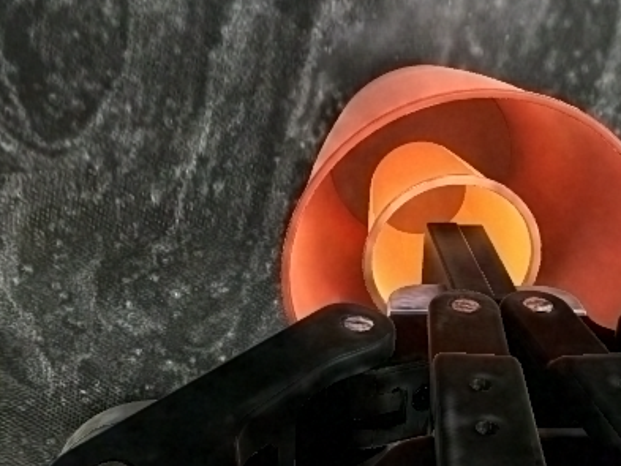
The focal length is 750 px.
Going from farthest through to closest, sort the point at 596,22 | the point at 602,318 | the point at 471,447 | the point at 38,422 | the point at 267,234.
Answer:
the point at 38,422 → the point at 267,234 → the point at 596,22 → the point at 602,318 → the point at 471,447

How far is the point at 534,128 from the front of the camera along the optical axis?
195 millimetres

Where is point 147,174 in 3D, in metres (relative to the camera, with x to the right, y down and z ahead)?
(-0.049, -0.017, 0.226)

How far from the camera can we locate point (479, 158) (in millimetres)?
221

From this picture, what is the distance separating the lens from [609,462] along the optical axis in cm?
8.9

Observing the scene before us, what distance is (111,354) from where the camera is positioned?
0.821ft

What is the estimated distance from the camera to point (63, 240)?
23.5cm

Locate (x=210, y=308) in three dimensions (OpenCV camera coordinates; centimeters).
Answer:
(-3.2, 2.5, 24.3)

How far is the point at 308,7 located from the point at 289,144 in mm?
39

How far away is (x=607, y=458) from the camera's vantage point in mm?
90

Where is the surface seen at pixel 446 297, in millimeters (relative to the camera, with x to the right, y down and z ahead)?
(23, 11, 127)

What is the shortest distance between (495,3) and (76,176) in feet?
0.427

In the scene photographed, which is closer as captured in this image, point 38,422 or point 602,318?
point 602,318

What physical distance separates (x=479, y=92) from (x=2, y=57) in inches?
5.63

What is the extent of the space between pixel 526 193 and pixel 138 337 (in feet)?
0.431

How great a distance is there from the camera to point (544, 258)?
0.631 ft

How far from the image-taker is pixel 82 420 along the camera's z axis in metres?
0.261

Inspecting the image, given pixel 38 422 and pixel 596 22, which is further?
pixel 38 422

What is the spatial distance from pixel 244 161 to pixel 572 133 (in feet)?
0.319

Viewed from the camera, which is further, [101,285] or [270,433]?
[101,285]

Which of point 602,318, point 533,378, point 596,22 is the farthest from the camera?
point 596,22

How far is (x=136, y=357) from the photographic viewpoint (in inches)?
9.87

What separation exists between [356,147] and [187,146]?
50 millimetres
